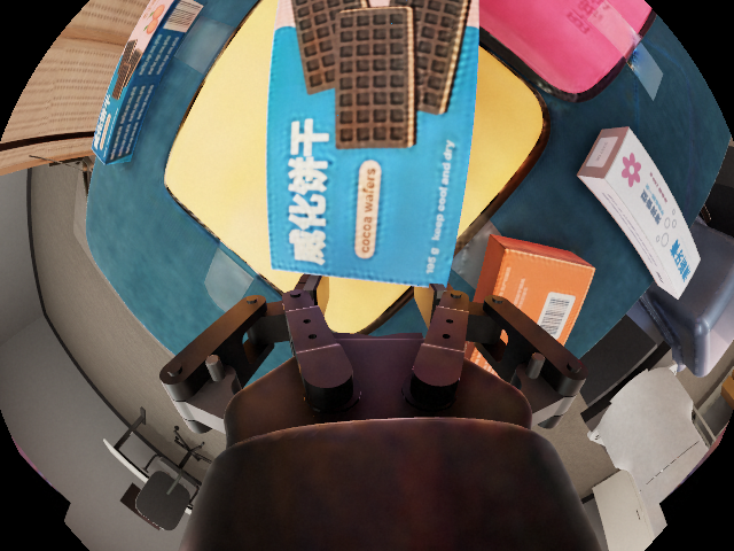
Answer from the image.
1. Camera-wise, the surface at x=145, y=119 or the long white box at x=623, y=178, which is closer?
long white box at x=623, y=178
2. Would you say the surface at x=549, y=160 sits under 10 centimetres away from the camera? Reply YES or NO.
NO.
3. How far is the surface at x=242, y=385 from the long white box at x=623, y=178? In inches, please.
10.8
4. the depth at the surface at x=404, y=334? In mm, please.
90
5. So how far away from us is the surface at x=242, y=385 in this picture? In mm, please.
90
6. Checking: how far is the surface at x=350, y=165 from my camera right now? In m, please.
0.110
